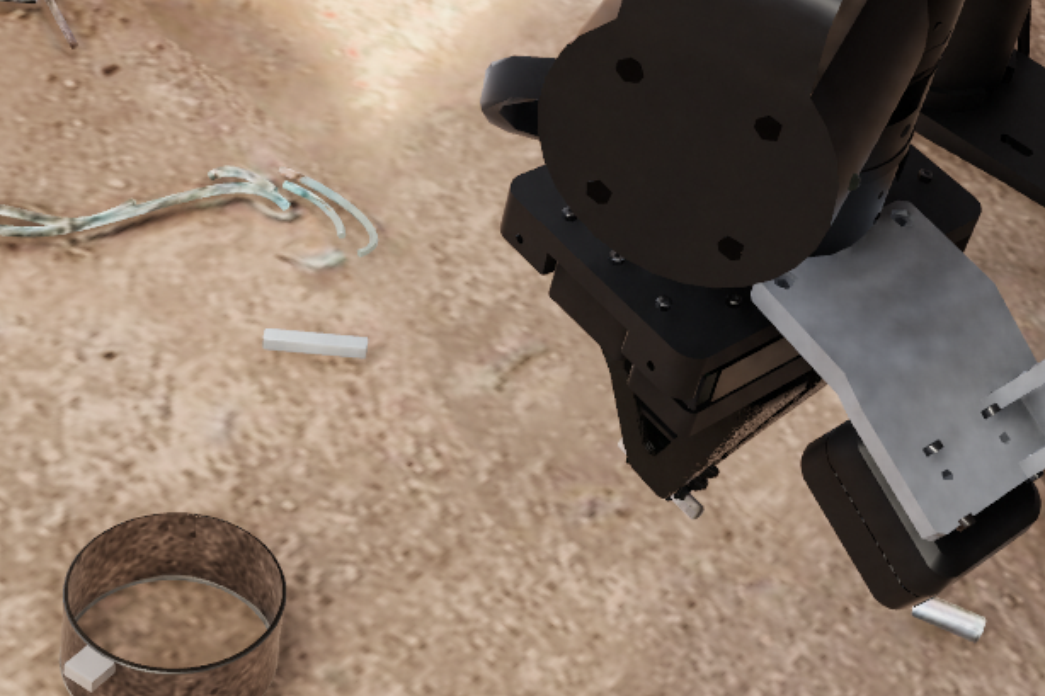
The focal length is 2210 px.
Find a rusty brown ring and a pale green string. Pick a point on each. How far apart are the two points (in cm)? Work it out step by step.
Rusty brown ring: pixel (102, 565), depth ~ 62.8 cm
Pale green string: pixel (28, 232), depth ~ 75.3 cm
Offset across the image ~ 11.0 cm
Depth offset = 75.3 - 62.8 = 12.5 cm
Straight-line distance = sqrt(offset across the image**2 + depth offset**2) = sqrt(11.0**2 + 12.5**2) = 16.7 cm
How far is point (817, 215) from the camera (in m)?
0.39
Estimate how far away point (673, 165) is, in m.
0.39
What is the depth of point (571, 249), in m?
0.48
